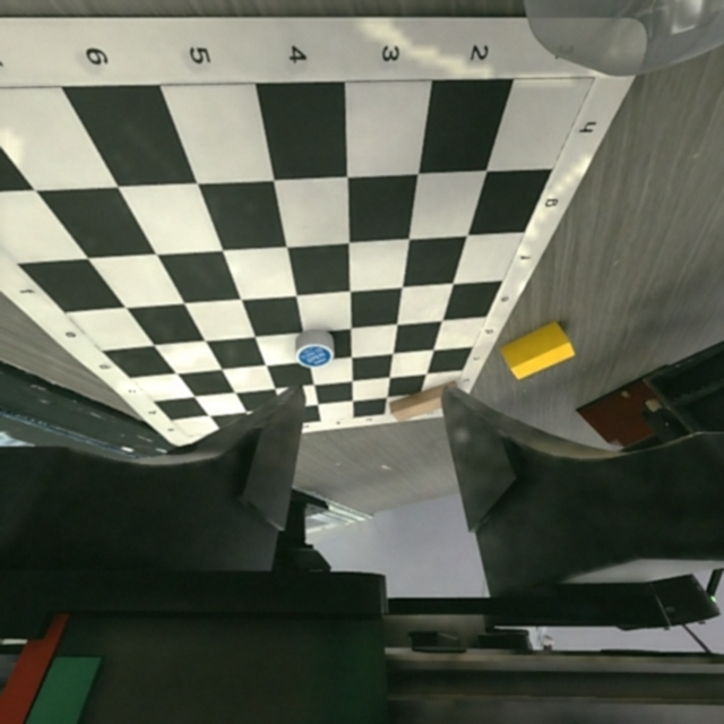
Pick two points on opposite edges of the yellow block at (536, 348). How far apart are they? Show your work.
Real size ≈ 3.4 cm
Edges: (529, 333), (546, 367)
Size in the image = √((546 - 529)² + (367 - 333)²) = 38 px
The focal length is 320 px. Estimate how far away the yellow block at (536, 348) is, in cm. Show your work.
Depth = focal length · real size / size in the image = 320 · 3.4 / 38 = 28.6 cm
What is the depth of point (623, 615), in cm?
6.5
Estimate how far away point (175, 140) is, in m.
0.141
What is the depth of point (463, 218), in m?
0.188
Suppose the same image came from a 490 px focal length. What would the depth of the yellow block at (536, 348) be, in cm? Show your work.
Depth = focal length · real size / size in the image = 490 · 3.4 / 38 = 43.8 cm
